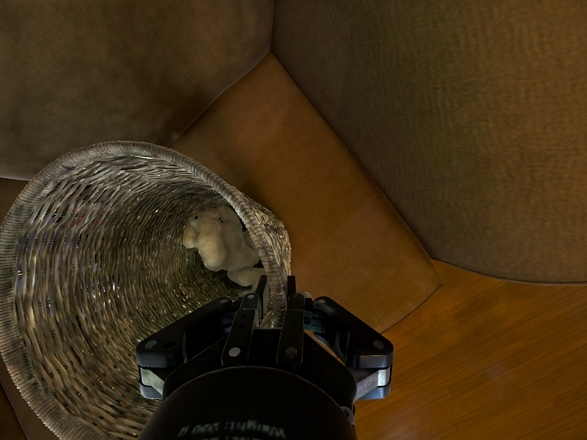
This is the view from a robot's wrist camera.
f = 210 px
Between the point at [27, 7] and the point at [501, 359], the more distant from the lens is the point at [501, 359].
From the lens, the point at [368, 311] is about 42.5 centimeters away.
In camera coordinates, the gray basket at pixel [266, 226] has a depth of 20.6 centimeters.
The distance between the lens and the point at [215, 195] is 33.2 centimeters.
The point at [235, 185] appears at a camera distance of 44.6 centimeters.
